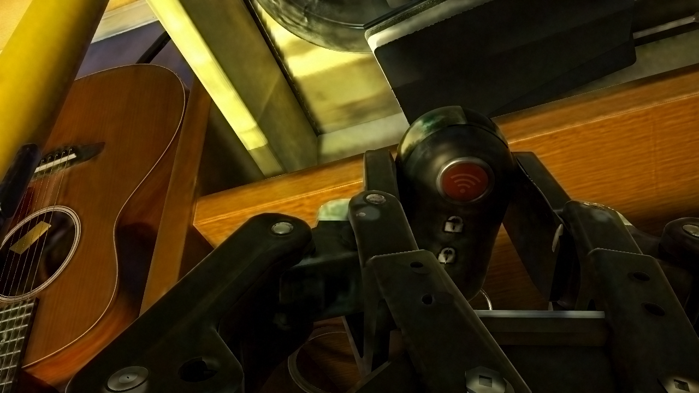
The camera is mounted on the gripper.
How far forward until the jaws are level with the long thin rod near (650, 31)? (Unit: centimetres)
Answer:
19
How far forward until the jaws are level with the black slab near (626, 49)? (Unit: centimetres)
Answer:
16
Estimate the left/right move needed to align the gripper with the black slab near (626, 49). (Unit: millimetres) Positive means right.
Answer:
123
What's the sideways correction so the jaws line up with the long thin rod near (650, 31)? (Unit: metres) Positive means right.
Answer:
0.15
